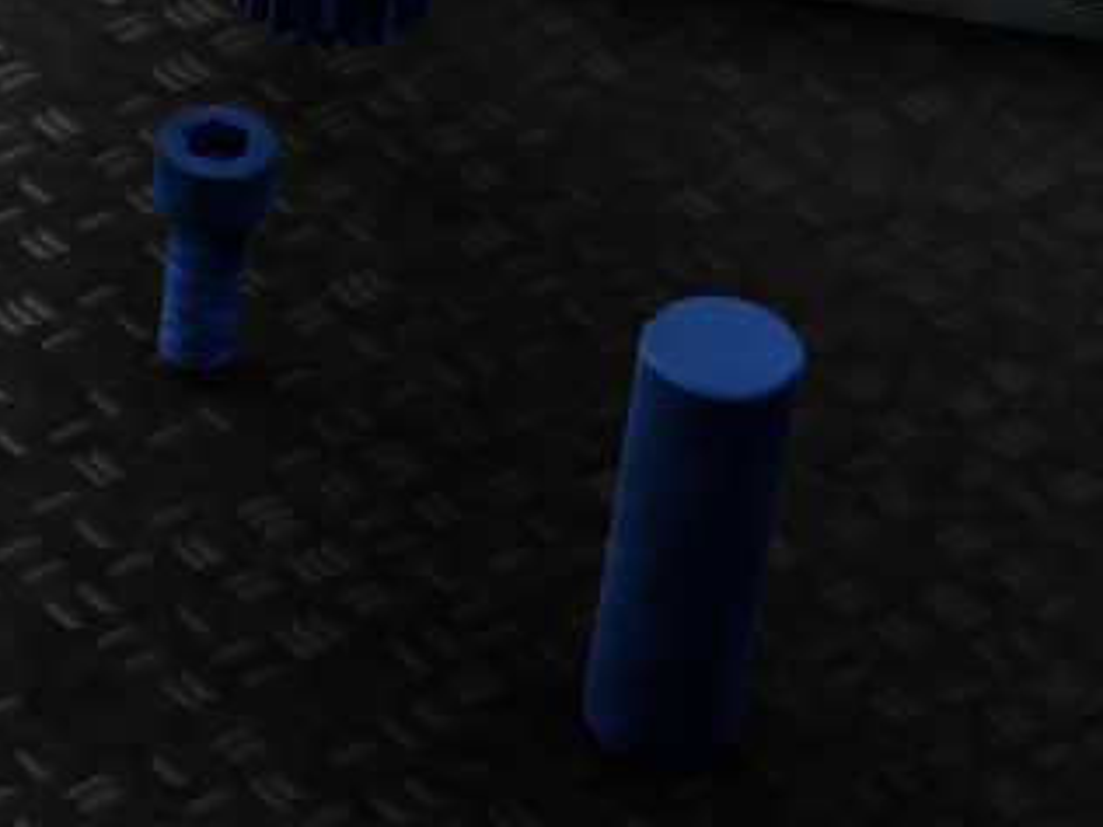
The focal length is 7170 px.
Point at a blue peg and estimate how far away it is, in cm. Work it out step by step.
Location: (727, 375)
Edges: (615, 519), (771, 544)
Size in the image = √((771 − 615)² + (544 − 519)²) = 158 px
Physical size ≈ 1.6 cm
Depth = focal length × physical size / size in the image = 7170 × 1.6 / 158 = 72.6 cm
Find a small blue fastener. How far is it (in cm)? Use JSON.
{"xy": [190, 183], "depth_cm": 75.5}
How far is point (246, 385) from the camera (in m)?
0.773
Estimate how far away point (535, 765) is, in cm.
72.7
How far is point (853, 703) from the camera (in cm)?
73.8
